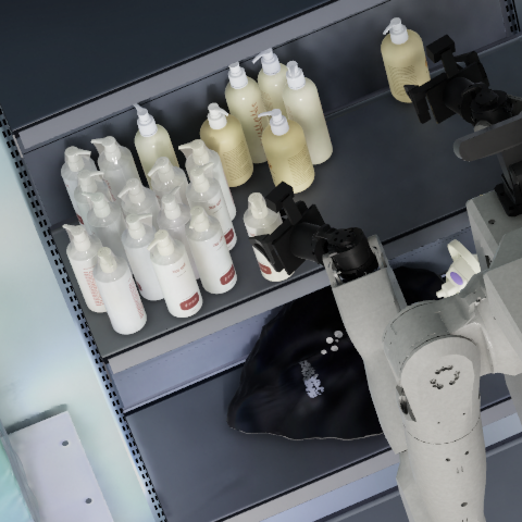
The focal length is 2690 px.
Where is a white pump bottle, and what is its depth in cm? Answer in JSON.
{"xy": [178, 282], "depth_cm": 436.5}
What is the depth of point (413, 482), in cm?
412.3
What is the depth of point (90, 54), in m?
4.104
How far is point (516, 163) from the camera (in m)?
3.760
